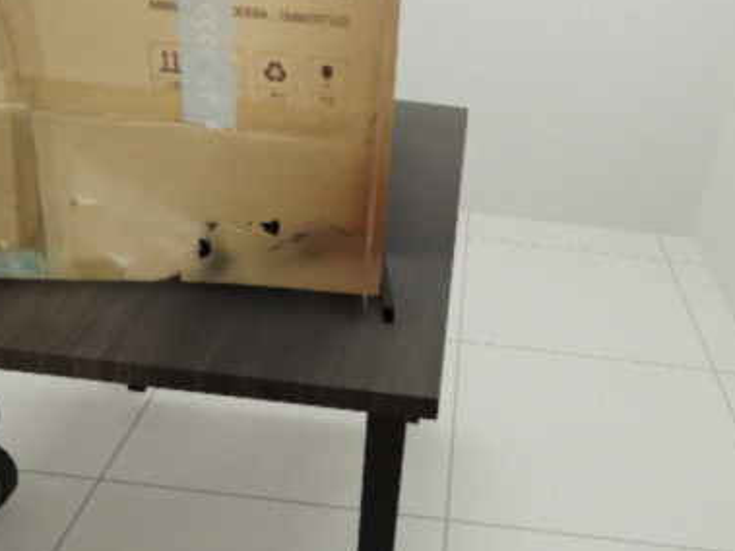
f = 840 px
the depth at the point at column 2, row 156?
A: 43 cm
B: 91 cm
B
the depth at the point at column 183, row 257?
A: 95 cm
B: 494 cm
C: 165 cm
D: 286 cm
A
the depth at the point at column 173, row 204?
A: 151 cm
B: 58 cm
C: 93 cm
C
